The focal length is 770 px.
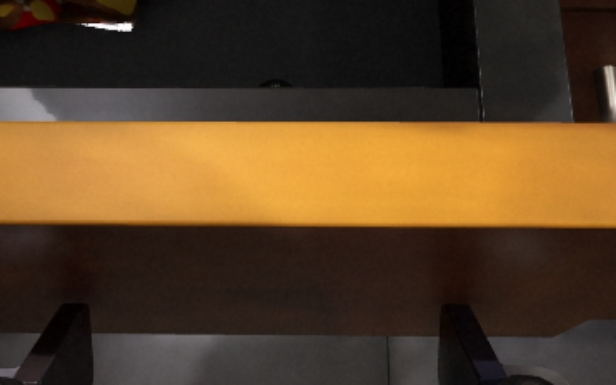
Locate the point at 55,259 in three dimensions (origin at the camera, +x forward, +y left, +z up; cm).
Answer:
(14.8, 4.9, -1.3)

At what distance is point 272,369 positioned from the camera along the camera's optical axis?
97.1 cm

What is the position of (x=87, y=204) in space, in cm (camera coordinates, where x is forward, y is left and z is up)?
(12.8, 3.7, -0.2)

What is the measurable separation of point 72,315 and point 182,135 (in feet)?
0.221

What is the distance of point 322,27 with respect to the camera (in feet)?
0.738

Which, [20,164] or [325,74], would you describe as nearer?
[20,164]

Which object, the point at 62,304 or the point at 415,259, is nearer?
the point at 415,259

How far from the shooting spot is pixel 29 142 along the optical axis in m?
0.131

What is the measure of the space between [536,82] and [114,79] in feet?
0.386

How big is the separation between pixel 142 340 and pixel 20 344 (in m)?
0.155

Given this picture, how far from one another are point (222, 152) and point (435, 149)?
36 millimetres

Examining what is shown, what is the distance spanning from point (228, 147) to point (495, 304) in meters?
0.088

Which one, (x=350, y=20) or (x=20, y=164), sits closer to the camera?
(x=20, y=164)

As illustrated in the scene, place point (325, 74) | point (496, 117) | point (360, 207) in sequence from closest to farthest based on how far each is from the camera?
point (360, 207), point (496, 117), point (325, 74)

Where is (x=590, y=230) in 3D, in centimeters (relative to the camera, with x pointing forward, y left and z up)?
(13.0, -4.6, -0.6)

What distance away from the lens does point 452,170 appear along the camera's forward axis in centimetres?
13.1

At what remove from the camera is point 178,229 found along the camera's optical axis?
129mm

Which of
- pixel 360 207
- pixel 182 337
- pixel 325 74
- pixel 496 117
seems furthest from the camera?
pixel 182 337

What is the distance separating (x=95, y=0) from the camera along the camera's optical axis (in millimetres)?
213

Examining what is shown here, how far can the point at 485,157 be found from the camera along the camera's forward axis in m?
0.132

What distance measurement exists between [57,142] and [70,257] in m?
0.026

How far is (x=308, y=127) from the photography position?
0.133m

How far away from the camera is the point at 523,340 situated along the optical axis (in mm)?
987
